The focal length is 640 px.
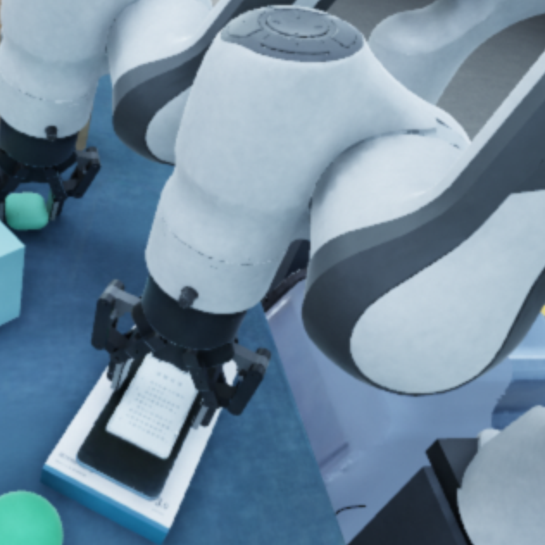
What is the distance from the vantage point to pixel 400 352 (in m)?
0.29

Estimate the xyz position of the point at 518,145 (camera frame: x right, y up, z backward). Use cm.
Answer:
(8.9, 4.7, -24.8)

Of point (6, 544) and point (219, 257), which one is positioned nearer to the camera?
point (219, 257)

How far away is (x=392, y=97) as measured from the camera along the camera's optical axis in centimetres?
33.7

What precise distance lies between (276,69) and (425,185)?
0.09 metres

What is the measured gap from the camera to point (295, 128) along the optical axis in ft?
1.04

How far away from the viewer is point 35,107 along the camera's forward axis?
508 millimetres

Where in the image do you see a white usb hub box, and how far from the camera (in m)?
(73, 487), 0.483 m

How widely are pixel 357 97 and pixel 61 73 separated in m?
0.28

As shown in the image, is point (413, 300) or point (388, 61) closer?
point (413, 300)

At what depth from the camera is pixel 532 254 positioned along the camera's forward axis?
271 mm

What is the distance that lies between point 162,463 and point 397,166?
1.037 feet

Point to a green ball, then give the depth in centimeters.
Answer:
[25, 525], 41.0 centimeters

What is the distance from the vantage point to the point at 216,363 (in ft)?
1.57

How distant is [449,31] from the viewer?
0.74 metres

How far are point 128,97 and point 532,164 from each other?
290mm

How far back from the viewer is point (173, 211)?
37.4 centimetres

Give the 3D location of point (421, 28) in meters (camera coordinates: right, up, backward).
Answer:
(0.169, 0.284, -0.758)
